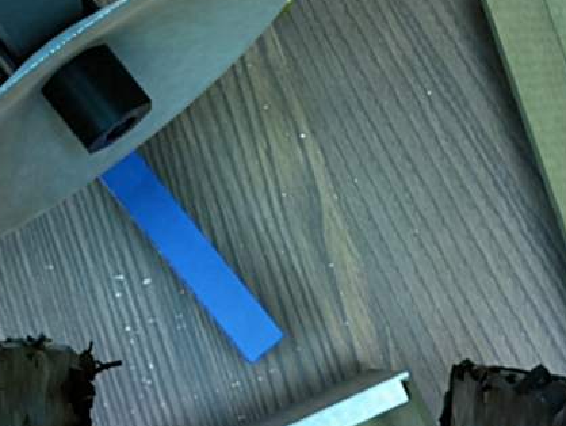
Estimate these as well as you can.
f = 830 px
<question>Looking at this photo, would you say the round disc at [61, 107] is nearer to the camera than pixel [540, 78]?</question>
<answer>Yes.</answer>
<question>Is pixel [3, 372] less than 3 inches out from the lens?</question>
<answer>Yes.</answer>
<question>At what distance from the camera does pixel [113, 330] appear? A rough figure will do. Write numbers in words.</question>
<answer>Thirteen inches.</answer>
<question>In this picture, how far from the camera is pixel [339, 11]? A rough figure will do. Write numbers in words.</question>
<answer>Fourteen inches.</answer>
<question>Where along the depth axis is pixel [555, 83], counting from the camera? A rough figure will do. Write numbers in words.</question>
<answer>Fourteen inches.</answer>
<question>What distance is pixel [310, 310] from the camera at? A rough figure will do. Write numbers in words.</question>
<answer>Thirteen inches.</answer>
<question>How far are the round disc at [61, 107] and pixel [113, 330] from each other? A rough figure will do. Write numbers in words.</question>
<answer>Five inches.</answer>
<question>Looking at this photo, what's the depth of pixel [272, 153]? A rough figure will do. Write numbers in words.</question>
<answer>Fourteen inches.</answer>
